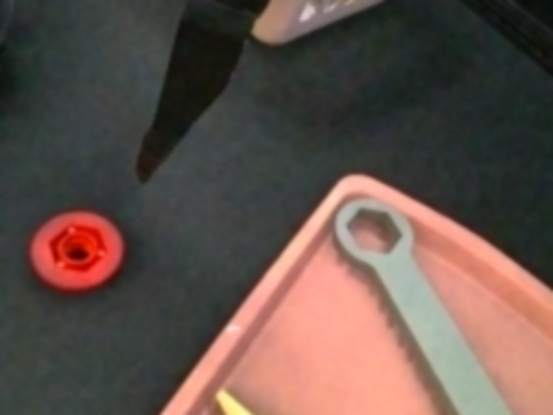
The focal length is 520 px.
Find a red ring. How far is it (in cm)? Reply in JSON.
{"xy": [42, 258], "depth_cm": 20.5}
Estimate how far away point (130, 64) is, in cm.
30.6
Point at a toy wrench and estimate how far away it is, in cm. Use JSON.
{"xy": [401, 285], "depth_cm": 23.5}
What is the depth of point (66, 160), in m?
0.253
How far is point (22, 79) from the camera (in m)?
0.279
